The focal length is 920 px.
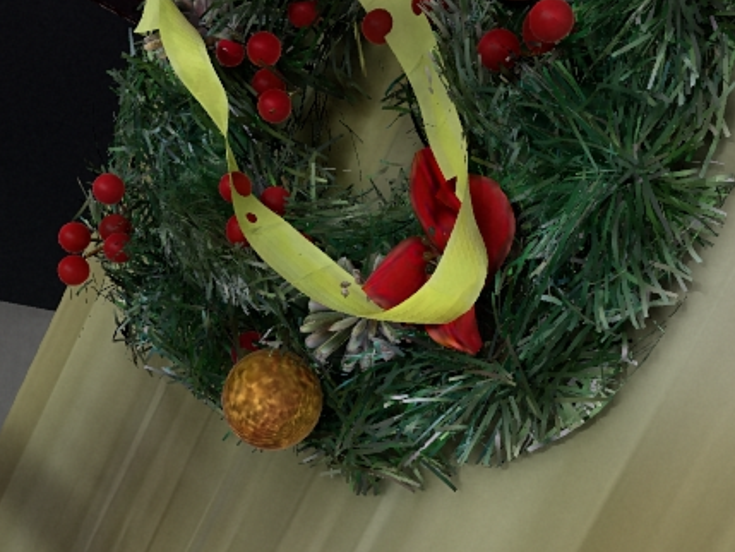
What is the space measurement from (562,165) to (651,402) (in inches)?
3.58

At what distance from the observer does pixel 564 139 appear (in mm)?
314

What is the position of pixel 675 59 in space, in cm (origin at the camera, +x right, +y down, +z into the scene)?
(10.6, -7.4, 31.7)

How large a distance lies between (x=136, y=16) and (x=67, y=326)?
372 millimetres

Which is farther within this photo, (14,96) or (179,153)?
(14,96)

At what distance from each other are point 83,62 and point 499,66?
1.283 metres

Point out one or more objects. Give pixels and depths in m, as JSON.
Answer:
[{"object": "green wreath", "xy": [528, 203], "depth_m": 0.329}]

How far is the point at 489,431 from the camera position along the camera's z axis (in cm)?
36.6

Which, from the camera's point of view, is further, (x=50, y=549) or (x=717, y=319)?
(x=50, y=549)

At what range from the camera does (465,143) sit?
30.6 centimetres

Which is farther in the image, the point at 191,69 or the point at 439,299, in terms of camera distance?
the point at 191,69

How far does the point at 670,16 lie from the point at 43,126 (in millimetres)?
1321

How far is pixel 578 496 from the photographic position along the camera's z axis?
0.341 m

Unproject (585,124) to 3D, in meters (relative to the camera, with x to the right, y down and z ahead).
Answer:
(0.073, -0.051, 0.310)

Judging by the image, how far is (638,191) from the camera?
31.6 cm

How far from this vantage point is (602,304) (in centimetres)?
31.6

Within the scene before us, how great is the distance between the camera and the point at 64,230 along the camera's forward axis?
1.380 feet

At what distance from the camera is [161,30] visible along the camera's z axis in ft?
1.269
